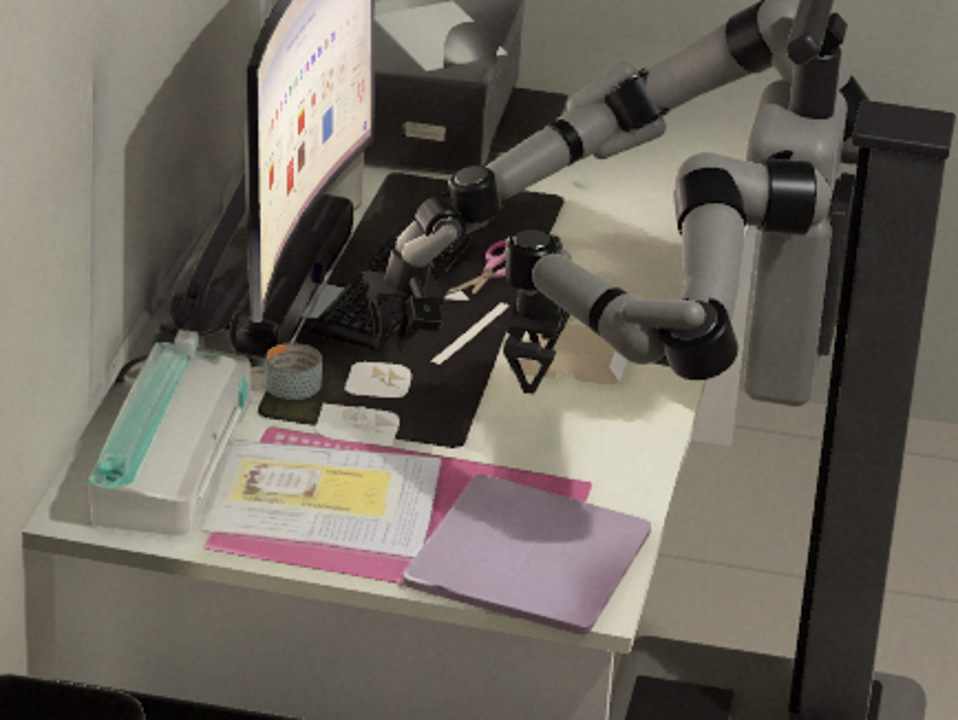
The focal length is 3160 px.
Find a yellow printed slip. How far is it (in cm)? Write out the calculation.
Location: (360, 493)
Opposite edges: (232, 480), (399, 496)
Size in the image = √((399 − 232)² + (496 − 480)²) = 168 px
Real size ≈ 21.8 cm
Distance from the camera = focal length × real size / size in the image = 3160 × 21.8 / 168 = 410.0 cm
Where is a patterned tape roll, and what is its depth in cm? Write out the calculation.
Location: (305, 365)
Opposite edges: (264, 371), (321, 371)
Size in the image = 321 − 264 = 57 px
Real size ≈ 7.7 cm
Distance from the camera = focal length × real size / size in the image = 3160 × 7.7 / 57 = 426.9 cm
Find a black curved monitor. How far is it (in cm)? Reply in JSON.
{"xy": [321, 85], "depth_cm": 447.3}
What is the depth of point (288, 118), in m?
4.317
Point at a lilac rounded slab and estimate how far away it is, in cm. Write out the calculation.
Location: (555, 568)
Opposite edges: (435, 528), (622, 579)
Size in the image = √((622 − 435)² + (579 − 528)²) = 194 px
Real size ≈ 25.5 cm
Distance from the camera = focal length × real size / size in the image = 3160 × 25.5 / 194 = 415.4 cm
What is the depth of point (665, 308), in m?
3.827
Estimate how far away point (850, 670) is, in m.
4.518
